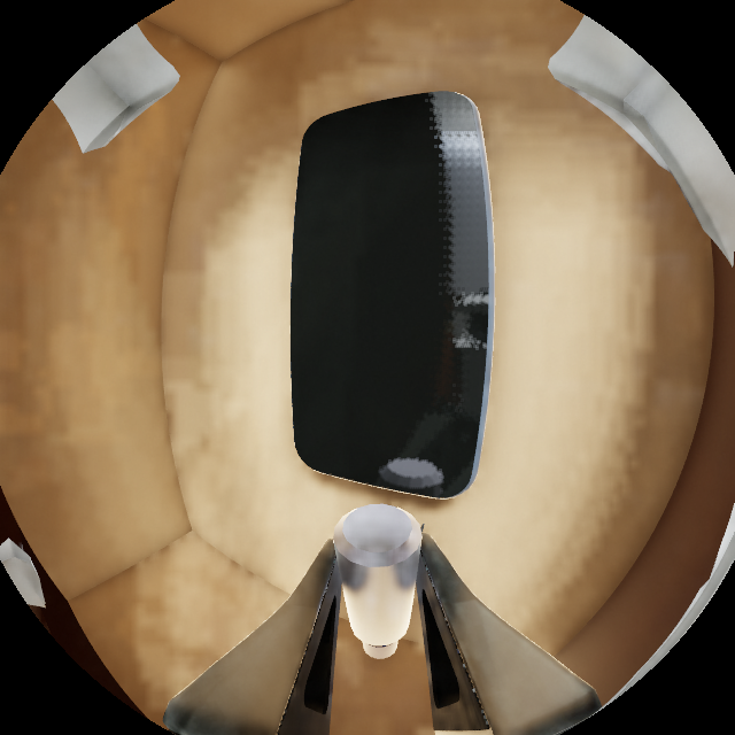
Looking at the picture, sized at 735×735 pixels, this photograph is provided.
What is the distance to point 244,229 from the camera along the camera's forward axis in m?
0.117

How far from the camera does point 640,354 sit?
0.063m

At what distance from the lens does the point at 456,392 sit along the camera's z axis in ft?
0.260

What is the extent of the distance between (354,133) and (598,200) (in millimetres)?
88

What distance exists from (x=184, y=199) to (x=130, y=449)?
0.168 metres

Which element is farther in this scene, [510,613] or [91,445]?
[91,445]

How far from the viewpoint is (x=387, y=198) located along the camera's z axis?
7.8 cm

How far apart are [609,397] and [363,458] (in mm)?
87

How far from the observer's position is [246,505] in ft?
0.470

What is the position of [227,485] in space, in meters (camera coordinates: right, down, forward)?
(-0.083, 0.070, 0.147)

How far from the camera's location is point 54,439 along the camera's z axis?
87mm

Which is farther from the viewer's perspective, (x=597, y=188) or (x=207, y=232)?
(x=207, y=232)

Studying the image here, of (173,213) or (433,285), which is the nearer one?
(433,285)

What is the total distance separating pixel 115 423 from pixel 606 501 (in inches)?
10.01

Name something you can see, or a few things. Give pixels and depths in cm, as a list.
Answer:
- small bottle [381,616]: 7.0 cm
- black phone [432,293]: 7.8 cm

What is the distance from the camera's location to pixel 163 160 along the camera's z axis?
0.395ft

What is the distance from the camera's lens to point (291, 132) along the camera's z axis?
10.0cm

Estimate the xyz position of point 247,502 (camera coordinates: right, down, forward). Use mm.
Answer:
(-69, 78, 142)
